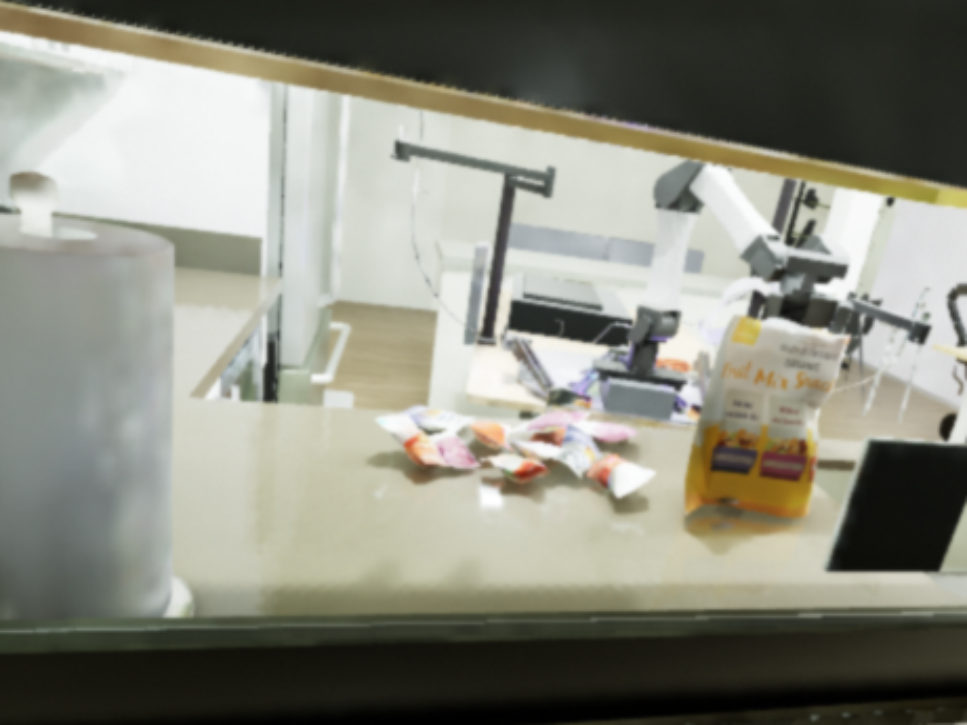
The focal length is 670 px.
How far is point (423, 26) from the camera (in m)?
0.321
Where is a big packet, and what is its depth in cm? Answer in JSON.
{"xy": [780, 394], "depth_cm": 86.7}
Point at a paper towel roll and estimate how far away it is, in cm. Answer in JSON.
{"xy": [68, 473], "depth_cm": 42.8}
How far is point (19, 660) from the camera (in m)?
0.372
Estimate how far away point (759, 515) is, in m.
0.908
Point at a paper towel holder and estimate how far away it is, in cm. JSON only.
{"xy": [30, 185], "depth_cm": 41.2}
